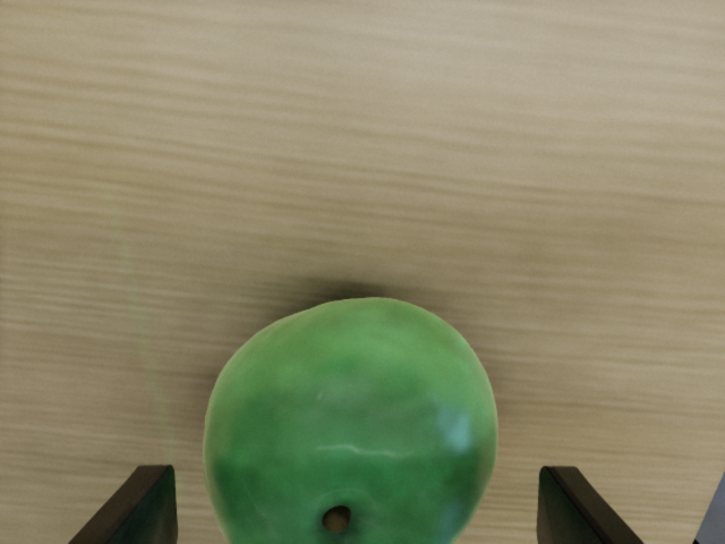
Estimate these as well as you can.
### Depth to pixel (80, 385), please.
I'd estimate 6.8 inches.

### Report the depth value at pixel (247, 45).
Depth: 5.4 inches.

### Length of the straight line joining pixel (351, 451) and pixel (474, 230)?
About 3.3 inches, straight-line.

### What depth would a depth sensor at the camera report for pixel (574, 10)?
Estimated at 5.3 inches.

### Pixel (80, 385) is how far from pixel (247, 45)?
Best guess: 5.0 inches.

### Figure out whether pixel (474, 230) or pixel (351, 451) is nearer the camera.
Closer: pixel (351, 451)

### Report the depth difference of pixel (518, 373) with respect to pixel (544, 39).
Just about 1.4 inches.

